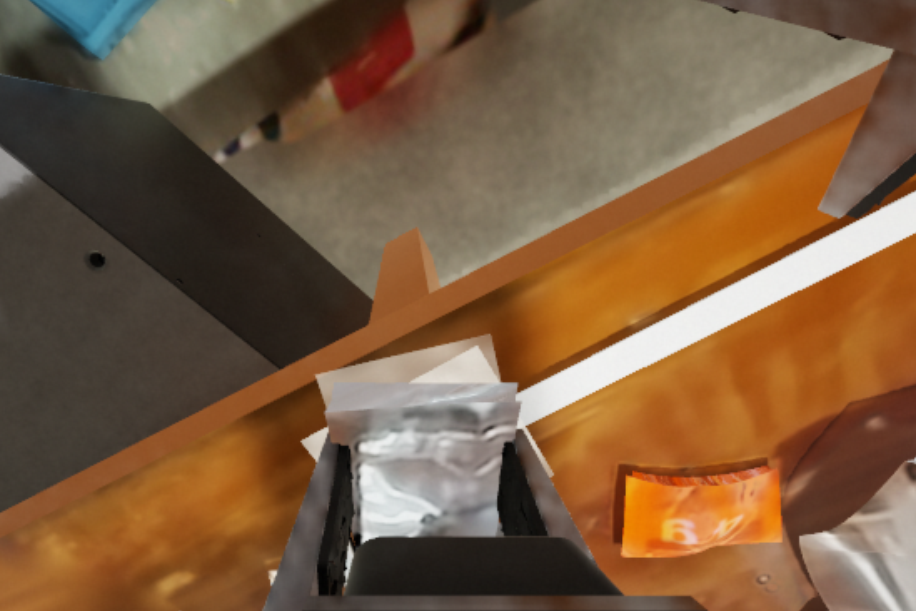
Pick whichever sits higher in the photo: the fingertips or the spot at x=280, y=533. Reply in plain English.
The fingertips are higher in the photo.
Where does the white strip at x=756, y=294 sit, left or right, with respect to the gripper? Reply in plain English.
The white strip at x=756, y=294 is positioned to the gripper's right.
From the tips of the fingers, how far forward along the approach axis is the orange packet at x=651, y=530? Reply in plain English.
To be level with the orange packet, the gripper must still advance 7 mm.
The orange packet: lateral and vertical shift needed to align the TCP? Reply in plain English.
Centering the claw on the orange packet means moving it 71 mm right and 28 mm down.
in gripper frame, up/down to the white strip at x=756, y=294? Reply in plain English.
In the end effector frame, the vertical misalignment between the approach axis and the white strip at x=756, y=294 is 47 mm up.
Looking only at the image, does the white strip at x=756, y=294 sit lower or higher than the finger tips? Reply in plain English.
The white strip at x=756, y=294 is higher in the image.
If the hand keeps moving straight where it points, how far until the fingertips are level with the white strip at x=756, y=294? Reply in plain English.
The axial distance from the jaws to the white strip at x=756, y=294 is 11 mm.
